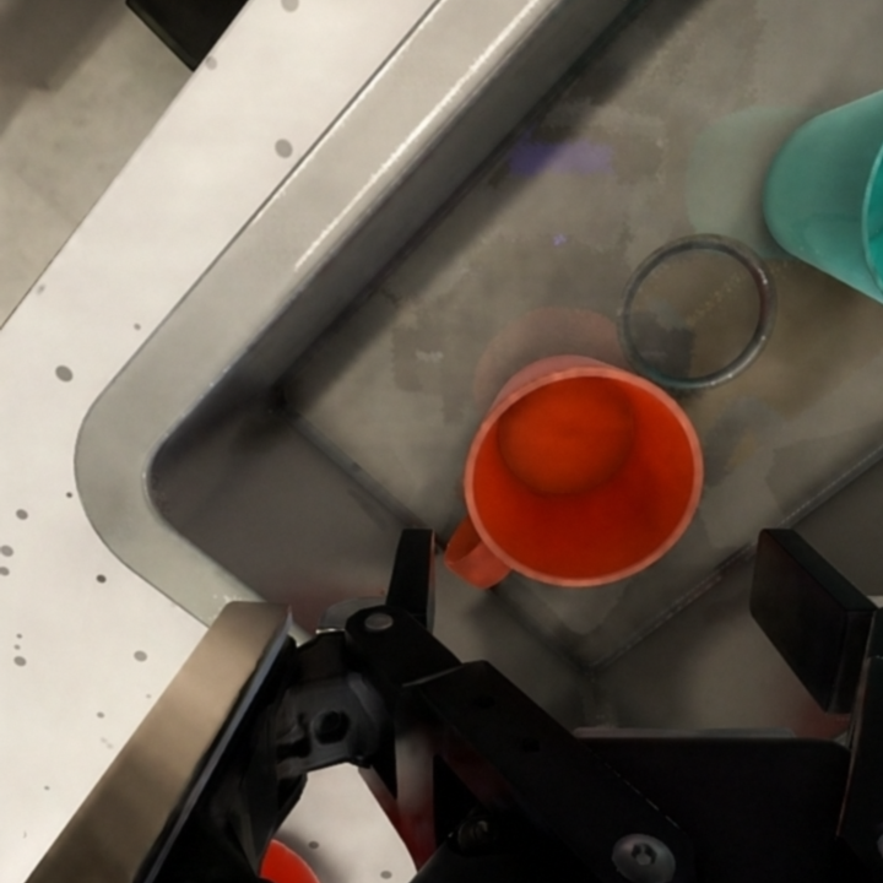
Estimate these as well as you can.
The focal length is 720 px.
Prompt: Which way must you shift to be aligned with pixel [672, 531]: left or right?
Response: right

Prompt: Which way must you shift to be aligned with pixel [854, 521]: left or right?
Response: right

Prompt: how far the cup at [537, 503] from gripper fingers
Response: 4.5 cm

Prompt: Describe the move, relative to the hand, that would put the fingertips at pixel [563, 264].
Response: 0.1 cm to the left, 5.9 cm up and 5.2 cm forward

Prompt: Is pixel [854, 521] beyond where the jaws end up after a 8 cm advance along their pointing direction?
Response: no

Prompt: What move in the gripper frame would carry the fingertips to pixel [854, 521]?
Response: 8.4 cm to the right, 1.1 cm down and 3.7 cm forward

